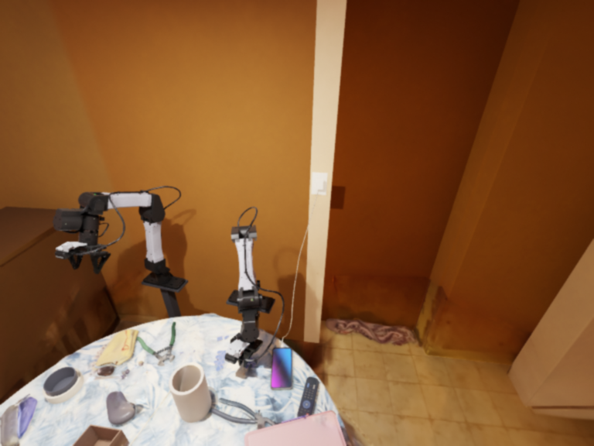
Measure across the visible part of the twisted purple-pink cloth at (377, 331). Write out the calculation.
Actual size ≈ 63.3 cm
Edge pixels: (326, 325), (415, 337)
Size in the image = √((415 - 326)² + (337 - 325)²) = 90 px
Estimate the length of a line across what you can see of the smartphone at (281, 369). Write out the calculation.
Actual size ≈ 15.6 cm
Edge pixels: (281, 347), (281, 390)
Size in the image = 390 - 347 = 43 px
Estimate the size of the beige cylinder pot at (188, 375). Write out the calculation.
Actual size ≈ 18.3 cm
Edge pixels: (182, 364), (197, 421)
Size in the image = √((197 - 182)² + (421 - 364)²) = 59 px
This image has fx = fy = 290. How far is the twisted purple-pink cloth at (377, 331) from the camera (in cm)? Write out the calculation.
Distance = focal length · actual size / size in the image = 290 · 63.3 / 90 = 204.0 cm
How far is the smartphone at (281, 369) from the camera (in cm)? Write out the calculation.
Distance = focal length · actual size / size in the image = 290 · 15.6 / 43 = 105.2 cm
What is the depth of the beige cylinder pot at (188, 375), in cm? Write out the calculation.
Distance = focal length · actual size / size in the image = 290 · 18.3 / 59 = 89.9 cm
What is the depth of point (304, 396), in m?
0.956
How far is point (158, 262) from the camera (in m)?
1.319
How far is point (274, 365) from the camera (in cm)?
105.7
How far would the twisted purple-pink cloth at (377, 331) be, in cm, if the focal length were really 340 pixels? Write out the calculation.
Distance = focal length · actual size / size in the image = 340 · 63.3 / 90 = 239.1 cm
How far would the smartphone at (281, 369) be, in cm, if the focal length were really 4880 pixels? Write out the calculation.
Distance = focal length · actual size / size in the image = 4880 · 15.6 / 43 = 1770.4 cm
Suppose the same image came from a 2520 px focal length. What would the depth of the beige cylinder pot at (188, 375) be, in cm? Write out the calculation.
Distance = focal length · actual size / size in the image = 2520 · 18.3 / 59 = 781.6 cm
